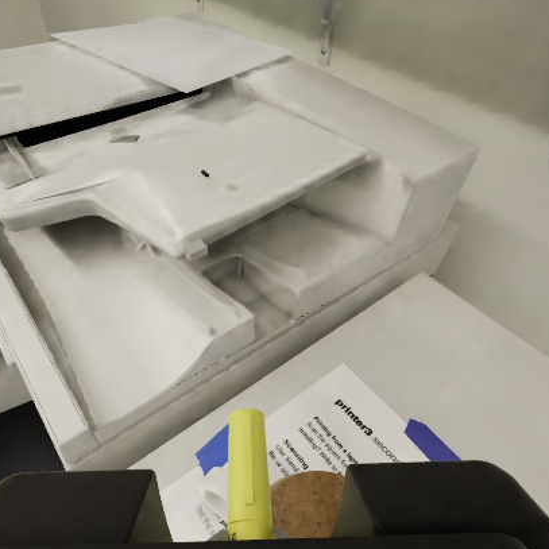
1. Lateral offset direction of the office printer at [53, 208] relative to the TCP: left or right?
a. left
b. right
a.
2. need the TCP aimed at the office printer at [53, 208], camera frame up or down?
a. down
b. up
b.
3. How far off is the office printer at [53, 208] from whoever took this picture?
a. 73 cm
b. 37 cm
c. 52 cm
b.
